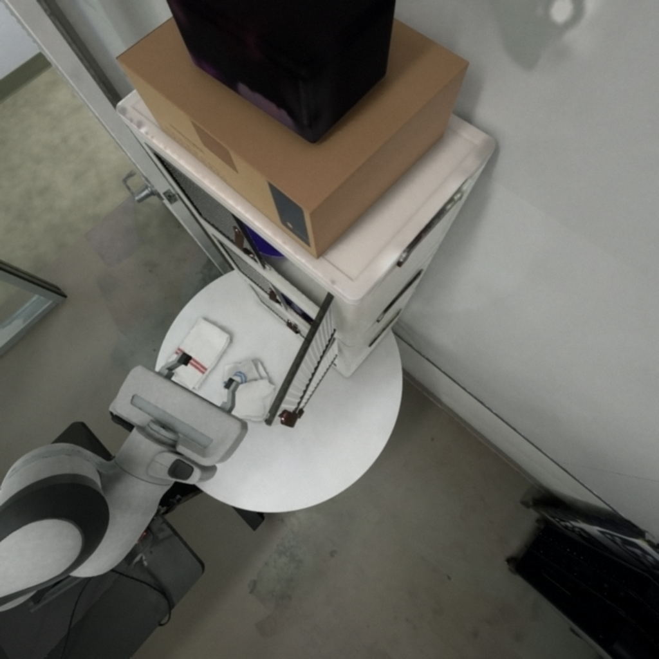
Prompt: Find the real distance, not the image one, between the room door at pixel (155,184) and the cabinet tier at pixel (327,323).
Options: 57.3 cm | 132.9 cm | 202.5 cm | 87.3 cm
Response: 87.3 cm

Prompt: I'd like to know which is nearer the camera: the room door at pixel (155,184) or the cabinet tier at pixel (327,323).
Options: the cabinet tier | the room door
Response: the cabinet tier

Prompt: Can you tell how far pixel (21,499) is from the camera?
Options: 9.2 cm | 20.6 cm | 13.8 cm | 30.7 cm
Response: 30.7 cm

Prompt: Depth estimate for pixel (411,612), please.
Options: 160.7 cm | 240.1 cm
Response: 160.7 cm

